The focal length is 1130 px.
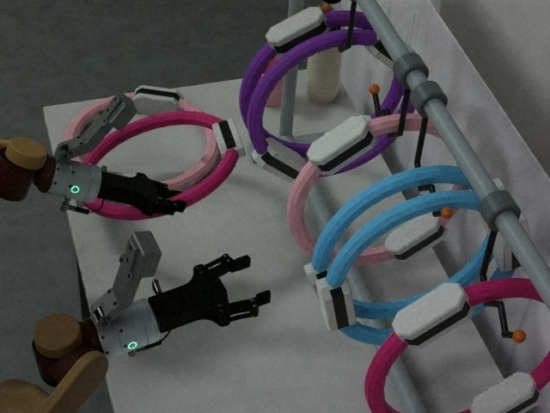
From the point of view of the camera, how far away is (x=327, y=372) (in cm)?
171.7

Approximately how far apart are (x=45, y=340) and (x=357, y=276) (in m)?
0.61

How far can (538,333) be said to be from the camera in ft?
5.67

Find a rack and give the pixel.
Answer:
(428,95)

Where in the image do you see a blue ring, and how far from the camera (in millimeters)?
(436, 175), 1448 millimeters

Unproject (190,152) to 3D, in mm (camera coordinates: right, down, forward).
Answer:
(-155, -98, 2069)

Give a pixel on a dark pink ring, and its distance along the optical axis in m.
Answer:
(227, 138), 1.862 m

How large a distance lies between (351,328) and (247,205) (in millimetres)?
500

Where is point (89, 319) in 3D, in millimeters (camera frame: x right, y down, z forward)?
(-227, 139, 1389)

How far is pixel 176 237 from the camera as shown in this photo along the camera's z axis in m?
1.91

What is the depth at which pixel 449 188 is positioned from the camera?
196.8cm

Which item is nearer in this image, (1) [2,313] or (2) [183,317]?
(2) [183,317]

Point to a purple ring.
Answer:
(282, 162)

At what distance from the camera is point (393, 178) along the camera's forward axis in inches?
56.81

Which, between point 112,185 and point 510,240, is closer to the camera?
point 510,240

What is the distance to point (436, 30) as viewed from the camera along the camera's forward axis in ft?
6.23

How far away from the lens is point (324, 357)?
1.74 m

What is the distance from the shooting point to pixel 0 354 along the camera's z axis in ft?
8.59

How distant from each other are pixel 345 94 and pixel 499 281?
3.182ft

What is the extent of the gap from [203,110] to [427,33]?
18.50 inches

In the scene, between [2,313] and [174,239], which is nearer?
[174,239]

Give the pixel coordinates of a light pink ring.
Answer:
[324,150]
